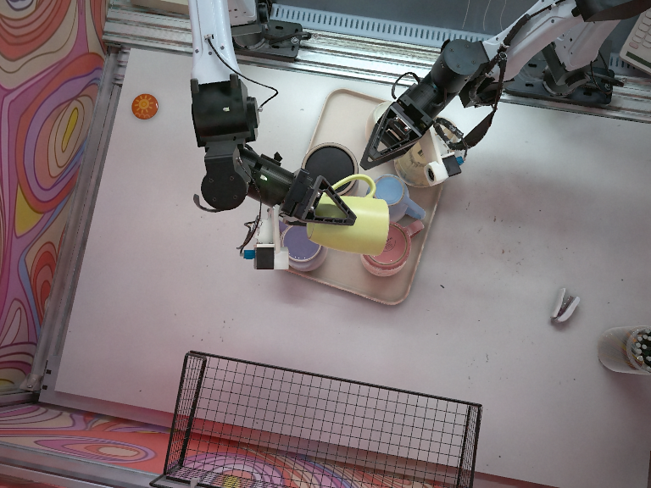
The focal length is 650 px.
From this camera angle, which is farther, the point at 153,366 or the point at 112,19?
the point at 112,19

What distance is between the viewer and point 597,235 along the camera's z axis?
1220 millimetres

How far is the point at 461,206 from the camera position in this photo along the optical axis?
4.076ft

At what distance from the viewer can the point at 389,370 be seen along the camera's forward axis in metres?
1.202

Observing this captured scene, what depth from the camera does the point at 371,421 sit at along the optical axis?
118.9cm

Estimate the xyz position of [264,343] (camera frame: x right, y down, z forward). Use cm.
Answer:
(-11.6, 18.8, 122.2)

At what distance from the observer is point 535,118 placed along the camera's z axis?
1261 mm

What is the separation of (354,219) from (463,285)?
1.335ft

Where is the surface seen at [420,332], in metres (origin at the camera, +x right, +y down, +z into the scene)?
(0.176, 0.165, 1.210)

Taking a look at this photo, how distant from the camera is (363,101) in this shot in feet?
4.203

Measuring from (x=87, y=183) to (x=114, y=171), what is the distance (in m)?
0.083

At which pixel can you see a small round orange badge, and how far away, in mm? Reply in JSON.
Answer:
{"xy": [147, 105], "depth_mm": 1300}

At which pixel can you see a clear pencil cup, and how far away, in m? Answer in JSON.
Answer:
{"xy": [614, 350], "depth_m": 1.101}

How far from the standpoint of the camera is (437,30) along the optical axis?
4.261 feet

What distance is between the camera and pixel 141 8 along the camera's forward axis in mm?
1347

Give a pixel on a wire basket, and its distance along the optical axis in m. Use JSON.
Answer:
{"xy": [198, 385], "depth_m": 0.855}

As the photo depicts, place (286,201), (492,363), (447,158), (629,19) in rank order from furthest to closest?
(629,19), (492,363), (447,158), (286,201)

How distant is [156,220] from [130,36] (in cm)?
40.1

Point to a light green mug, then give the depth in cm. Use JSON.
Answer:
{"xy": [375, 224], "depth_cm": 90.2}

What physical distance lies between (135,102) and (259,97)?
0.251m

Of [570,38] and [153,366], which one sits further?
[153,366]
